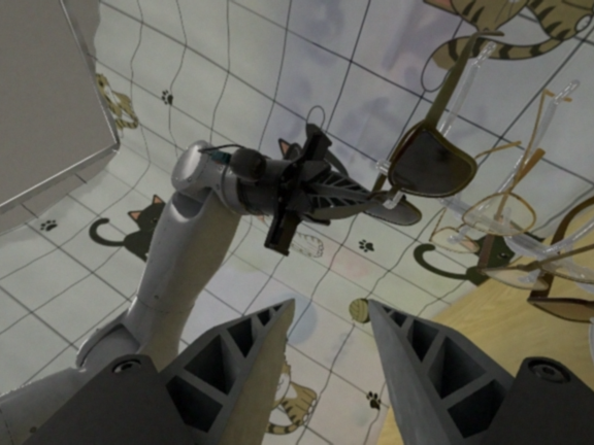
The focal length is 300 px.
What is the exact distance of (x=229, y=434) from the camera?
5.3 centimetres

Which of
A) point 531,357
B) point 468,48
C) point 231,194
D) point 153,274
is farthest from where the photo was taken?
point 153,274

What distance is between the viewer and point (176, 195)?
1.502 ft

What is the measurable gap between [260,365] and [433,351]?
40mm

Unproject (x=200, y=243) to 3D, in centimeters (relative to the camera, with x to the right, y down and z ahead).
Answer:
(-12.7, 2.7, 41.0)

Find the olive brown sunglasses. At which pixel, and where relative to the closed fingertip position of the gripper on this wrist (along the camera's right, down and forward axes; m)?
(430, 165), offset (0.076, -0.070, 0.081)

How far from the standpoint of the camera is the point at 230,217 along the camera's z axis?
419 mm

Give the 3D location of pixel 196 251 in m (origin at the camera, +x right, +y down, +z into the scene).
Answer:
(-0.133, 0.039, 0.412)

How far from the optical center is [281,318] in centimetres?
9.3

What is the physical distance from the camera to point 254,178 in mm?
302

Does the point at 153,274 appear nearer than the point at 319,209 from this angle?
No

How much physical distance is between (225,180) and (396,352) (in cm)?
32.4

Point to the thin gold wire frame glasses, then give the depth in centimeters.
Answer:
(504, 217), 19.4 centimeters

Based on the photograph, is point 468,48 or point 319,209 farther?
point 319,209

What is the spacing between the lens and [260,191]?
1.088 ft

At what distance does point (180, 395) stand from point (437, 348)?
0.057 m

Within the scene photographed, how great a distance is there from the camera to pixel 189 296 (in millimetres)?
446

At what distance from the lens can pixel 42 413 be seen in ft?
1.223

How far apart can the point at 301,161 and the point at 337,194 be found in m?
0.058
